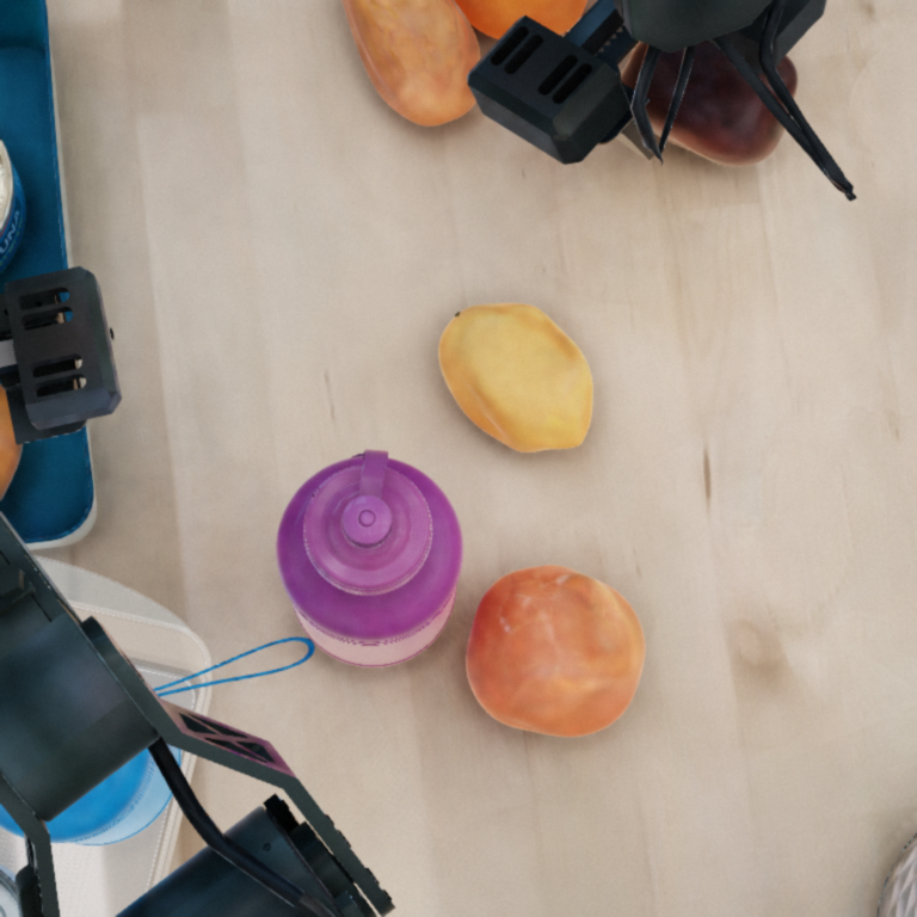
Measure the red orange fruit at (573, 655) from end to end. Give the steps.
Physical size ≈ 7.3 cm
Endpoints: (471, 630), (640, 672)
Size in the image = sqrt((640 - 471)^2 + (672 - 630)^2) = 174 px
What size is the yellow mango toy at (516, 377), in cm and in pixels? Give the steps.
Physical size ≈ 6.6 cm
Endpoints: (508, 302), (524, 452)
Size in the image = sqrt((524 - 508)^2 + (452 - 302)^2) = 151 px
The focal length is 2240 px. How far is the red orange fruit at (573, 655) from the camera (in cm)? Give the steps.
Depth = focal length * physical size / size in the image = 2240 * 7.3 / 174 = 94.0 cm
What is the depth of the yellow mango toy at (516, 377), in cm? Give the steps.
Depth = focal length * physical size / size in the image = 2240 * 6.6 / 151 = 97.9 cm
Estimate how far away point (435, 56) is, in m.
0.99
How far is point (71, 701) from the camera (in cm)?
58.1
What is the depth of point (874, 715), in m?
0.99
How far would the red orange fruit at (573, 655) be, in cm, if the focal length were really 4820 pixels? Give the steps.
Depth = focal length * physical size / size in the image = 4820 * 7.3 / 174 = 202.2 cm
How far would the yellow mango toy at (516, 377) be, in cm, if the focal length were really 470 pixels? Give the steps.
Depth = focal length * physical size / size in the image = 470 * 6.6 / 151 = 20.5 cm
